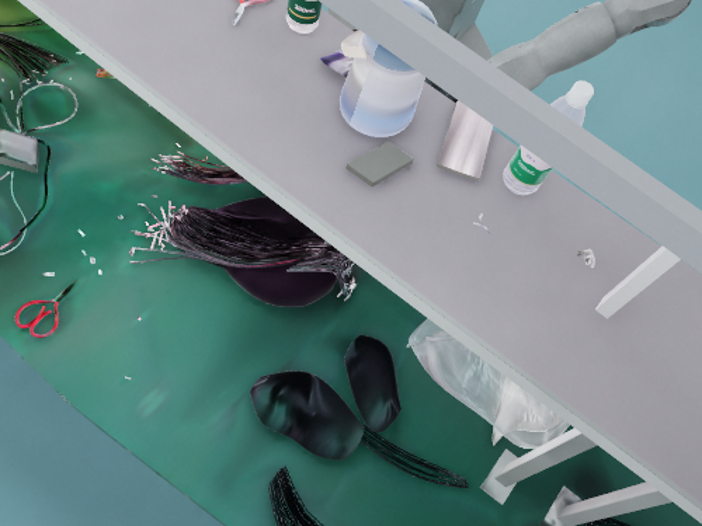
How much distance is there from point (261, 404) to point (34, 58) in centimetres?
103.8

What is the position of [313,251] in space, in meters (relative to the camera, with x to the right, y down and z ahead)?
(-0.077, -0.022, 1.433)

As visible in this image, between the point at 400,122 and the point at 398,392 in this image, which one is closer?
the point at 400,122

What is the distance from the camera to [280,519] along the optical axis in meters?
1.299

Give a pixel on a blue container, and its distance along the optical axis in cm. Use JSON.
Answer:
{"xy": [376, 111], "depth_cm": 115.0}

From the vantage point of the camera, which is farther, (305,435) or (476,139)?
(305,435)

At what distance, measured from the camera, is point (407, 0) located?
1079 millimetres

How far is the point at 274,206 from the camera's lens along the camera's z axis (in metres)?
1.608

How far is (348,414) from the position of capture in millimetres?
1399

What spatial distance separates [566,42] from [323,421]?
0.957 meters

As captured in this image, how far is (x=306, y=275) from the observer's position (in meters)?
1.464

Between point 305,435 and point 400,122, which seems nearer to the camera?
point 400,122

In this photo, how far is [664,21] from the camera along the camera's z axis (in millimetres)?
1551

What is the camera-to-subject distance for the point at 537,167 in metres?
1.134

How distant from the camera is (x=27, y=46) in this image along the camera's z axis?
1.729 meters

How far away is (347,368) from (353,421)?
11.9 centimetres

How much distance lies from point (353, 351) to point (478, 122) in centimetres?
52.7

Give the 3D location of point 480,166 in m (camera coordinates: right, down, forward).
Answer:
(0.217, -0.161, 1.205)
